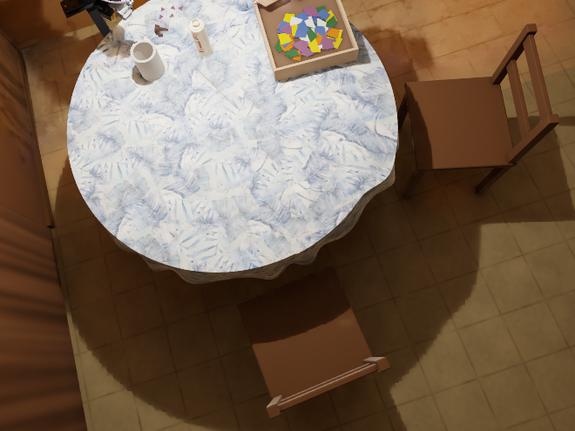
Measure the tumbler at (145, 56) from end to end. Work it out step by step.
Physical size ≈ 17.1 cm
Endpoints: (138, 41), (157, 79)
Apparent size = sqrt((157 - 138)^2 + (79 - 41)^2) = 42 px
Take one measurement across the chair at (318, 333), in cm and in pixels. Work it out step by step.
Physical size ≈ 39.7 cm
Endpoints: (257, 360), (356, 318)
Apparent size = sqrt((356 - 257)^2 + (360 - 318)^2) = 108 px
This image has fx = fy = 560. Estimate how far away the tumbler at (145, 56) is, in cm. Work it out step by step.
Distance = focal length * physical size / apparent size = 560 * 17.1 / 42 = 228.0 cm
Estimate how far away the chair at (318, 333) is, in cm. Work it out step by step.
Distance = focal length * physical size / apparent size = 560 * 39.7 / 108 = 205.9 cm
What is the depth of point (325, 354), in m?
2.04
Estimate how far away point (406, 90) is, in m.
2.38
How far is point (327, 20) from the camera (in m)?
2.13
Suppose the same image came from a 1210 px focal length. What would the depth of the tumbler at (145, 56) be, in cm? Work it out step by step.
Distance = focal length * physical size / apparent size = 1210 * 17.1 / 42 = 492.6 cm
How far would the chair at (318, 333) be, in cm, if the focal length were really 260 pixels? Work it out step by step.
Distance = focal length * physical size / apparent size = 260 * 39.7 / 108 = 95.6 cm
